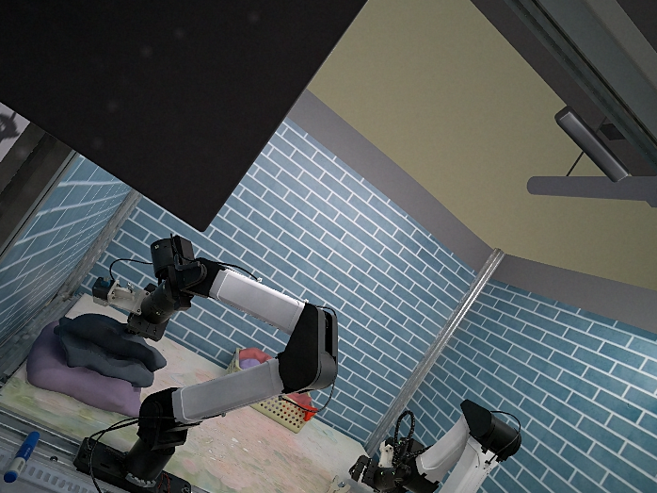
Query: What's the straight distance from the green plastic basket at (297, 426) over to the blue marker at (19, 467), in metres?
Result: It's about 0.93 m.
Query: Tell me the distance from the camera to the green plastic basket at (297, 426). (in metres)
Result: Roughly 1.46 m.
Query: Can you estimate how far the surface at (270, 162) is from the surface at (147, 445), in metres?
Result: Roughly 1.00 m in a straight line.
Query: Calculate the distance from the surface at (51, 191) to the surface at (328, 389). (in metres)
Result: approx 1.42 m
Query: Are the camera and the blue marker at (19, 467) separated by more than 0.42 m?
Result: yes
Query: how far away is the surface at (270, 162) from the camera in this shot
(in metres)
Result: Around 1.54 m.
